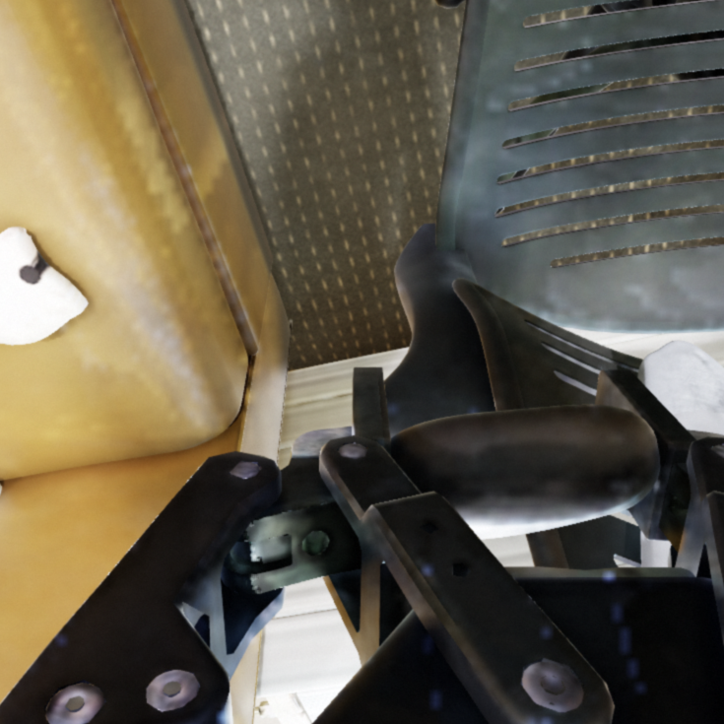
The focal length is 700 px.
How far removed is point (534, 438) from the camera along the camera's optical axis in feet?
0.41

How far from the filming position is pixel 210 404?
653 mm

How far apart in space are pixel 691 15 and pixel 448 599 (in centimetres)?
48.3

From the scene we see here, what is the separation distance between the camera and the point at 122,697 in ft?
0.24

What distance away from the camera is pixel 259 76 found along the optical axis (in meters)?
0.87

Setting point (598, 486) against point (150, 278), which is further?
point (150, 278)

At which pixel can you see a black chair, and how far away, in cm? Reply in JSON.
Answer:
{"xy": [467, 433], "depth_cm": 12.6}

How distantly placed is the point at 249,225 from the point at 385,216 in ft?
0.78

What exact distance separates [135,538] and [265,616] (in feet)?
1.67

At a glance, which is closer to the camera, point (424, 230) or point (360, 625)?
point (360, 625)

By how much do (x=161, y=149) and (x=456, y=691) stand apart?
59.3 cm

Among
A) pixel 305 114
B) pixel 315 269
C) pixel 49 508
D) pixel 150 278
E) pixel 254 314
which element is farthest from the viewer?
pixel 315 269

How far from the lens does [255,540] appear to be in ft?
0.38

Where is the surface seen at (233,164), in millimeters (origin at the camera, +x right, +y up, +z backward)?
(-152, 235, -818)

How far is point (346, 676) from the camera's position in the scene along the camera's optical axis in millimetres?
611

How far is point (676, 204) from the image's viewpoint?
525mm

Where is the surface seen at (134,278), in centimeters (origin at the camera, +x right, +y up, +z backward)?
(-18.2, 6.7, -55.5)

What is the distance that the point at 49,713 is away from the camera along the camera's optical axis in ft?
0.24
